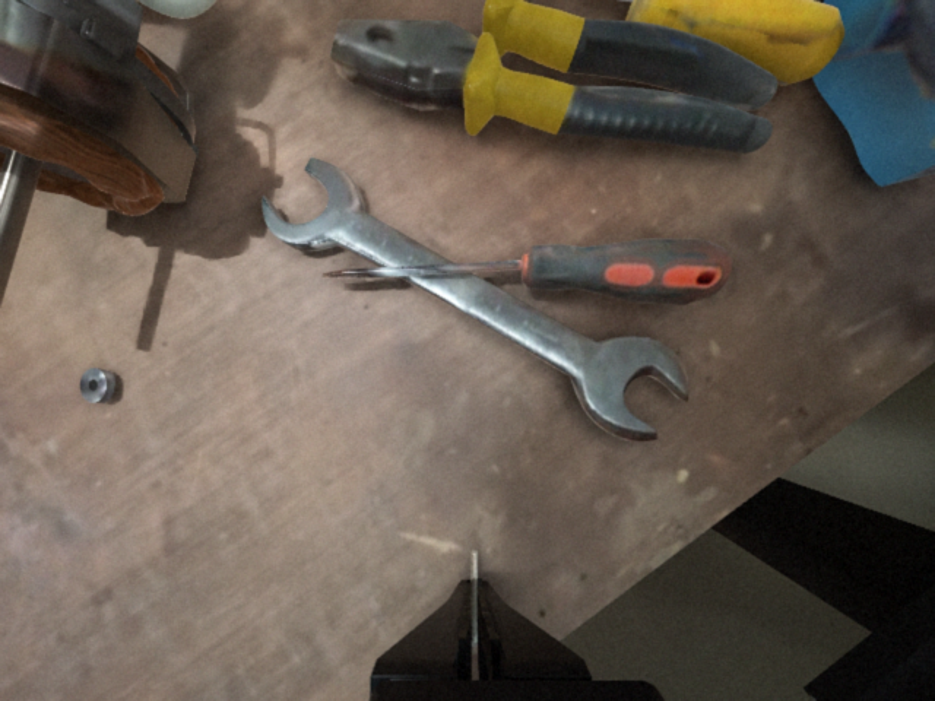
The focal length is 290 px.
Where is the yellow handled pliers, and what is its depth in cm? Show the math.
Pixel: (412, 76)
Opposite edges: (331, 57), (777, 86)
Size in pixels = sqrt((777 - 331)**2 + (86 - 57)**2) = 447 px
Real size ~ 22.4 cm
Distance = focal length * real size / size in pixels = 290 * 22.4 / 447 = 14.5 cm
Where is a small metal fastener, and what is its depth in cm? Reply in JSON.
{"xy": [98, 390], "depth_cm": 14.3}
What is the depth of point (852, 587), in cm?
18.4
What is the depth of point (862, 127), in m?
0.149
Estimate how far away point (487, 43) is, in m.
0.131
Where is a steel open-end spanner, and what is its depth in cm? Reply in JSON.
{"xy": [590, 368], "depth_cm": 14.0}
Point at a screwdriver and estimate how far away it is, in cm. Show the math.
Pixel: (681, 259)
Opposite edges: (329, 271), (730, 271)
Size in pixels = 730 - 329 = 401 px
Real size ~ 17.7 cm
Distance = focal length * real size / size in pixels = 290 * 17.7 / 401 = 12.8 cm
